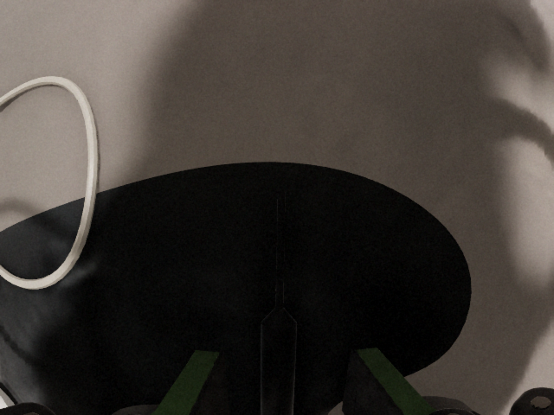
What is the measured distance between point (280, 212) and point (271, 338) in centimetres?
3.7

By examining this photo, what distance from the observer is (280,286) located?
0.078 metres

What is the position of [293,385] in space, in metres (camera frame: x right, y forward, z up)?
(0.005, 0.074, -0.056)

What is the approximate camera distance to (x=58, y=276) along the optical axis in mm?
80

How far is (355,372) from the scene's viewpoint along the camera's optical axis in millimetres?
66

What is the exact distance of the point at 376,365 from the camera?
0.061m

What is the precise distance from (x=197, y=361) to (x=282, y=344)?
25 millimetres

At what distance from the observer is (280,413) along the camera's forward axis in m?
0.070

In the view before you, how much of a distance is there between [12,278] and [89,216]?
2.32 inches

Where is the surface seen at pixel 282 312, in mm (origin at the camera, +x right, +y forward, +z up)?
(2, 77, -31)

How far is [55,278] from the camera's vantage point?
8.0 cm

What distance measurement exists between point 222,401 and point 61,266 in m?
0.077

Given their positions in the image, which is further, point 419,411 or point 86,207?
point 86,207

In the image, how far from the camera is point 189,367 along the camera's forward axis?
2.37 inches

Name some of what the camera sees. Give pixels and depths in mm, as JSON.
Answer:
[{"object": "white power cord", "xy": [55, 276], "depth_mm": 79}, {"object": "black screwdriver", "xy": [274, 360], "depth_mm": 72}]

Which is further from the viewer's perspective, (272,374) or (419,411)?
(272,374)

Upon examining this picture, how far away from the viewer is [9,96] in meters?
0.087
